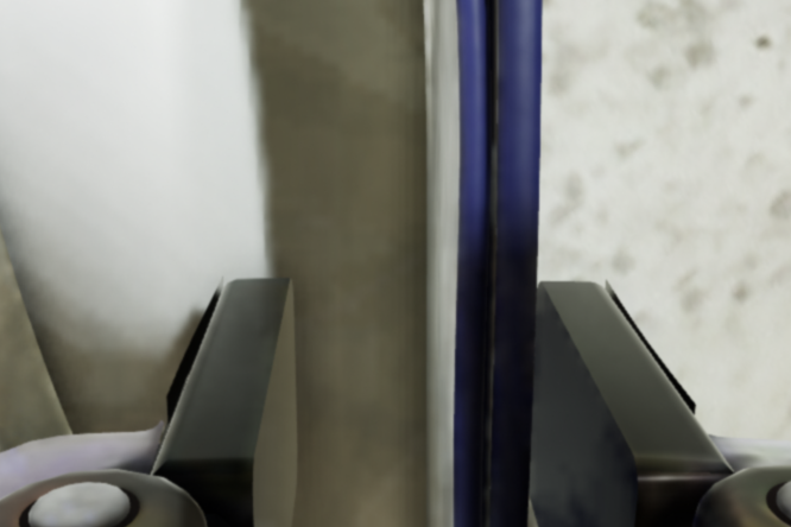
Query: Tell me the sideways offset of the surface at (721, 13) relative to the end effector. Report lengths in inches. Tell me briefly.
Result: Should be 1.5 in to the right.
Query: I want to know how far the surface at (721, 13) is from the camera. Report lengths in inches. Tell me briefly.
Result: About 4.8 in from the camera.
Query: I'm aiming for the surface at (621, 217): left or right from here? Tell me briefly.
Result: That's right.
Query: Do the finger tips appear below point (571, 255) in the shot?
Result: Yes.
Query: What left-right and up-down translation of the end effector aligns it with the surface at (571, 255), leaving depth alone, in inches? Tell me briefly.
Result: Move 0.9 in to the right and 0.1 in up to align with the surface at (571, 255).
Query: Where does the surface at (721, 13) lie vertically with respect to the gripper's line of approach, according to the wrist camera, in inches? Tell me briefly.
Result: The surface at (721, 13) is 1.2 in up.
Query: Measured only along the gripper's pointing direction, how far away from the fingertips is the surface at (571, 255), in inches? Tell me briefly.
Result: I'd say 1.3 in.
